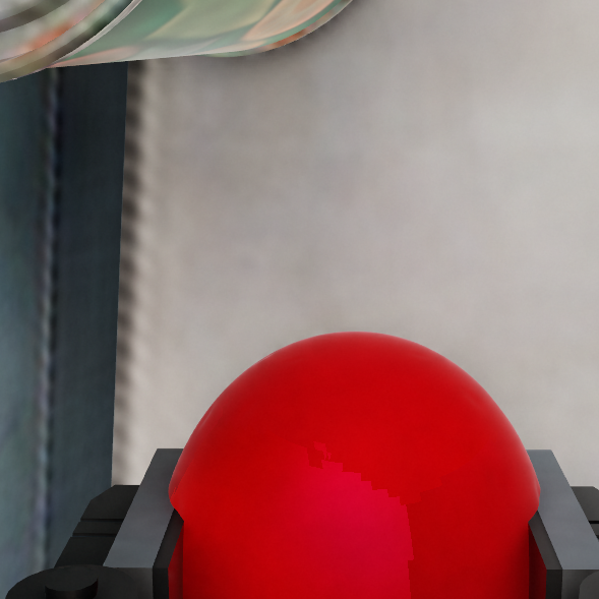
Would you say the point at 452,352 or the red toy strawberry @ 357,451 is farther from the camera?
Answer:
The point at 452,352.
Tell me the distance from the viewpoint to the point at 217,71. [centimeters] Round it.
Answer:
Approximately 19 centimeters.
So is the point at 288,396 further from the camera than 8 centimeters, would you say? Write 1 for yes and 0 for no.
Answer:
1
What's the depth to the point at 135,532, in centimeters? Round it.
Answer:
Approximately 13 centimeters.
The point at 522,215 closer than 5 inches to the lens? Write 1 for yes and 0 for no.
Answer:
0
